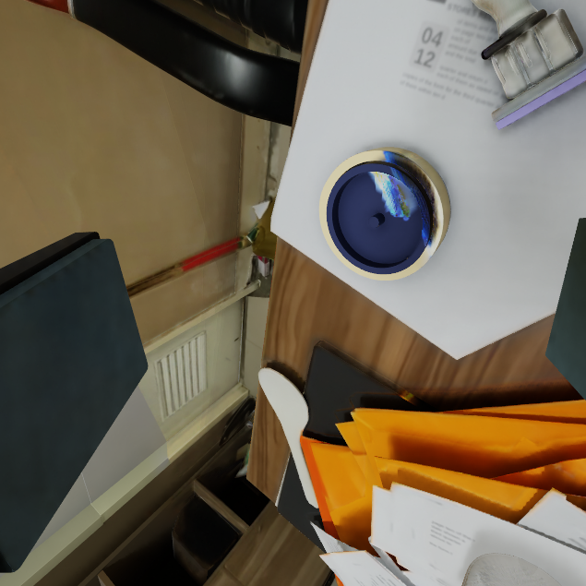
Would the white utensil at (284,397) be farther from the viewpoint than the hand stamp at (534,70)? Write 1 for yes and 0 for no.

1

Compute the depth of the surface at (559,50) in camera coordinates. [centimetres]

15.6 centimetres

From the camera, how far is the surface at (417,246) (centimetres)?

23.8 centimetres

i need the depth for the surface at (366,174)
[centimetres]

24.8 centimetres

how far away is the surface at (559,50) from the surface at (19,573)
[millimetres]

1722 millimetres

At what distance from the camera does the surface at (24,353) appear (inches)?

1.9 inches

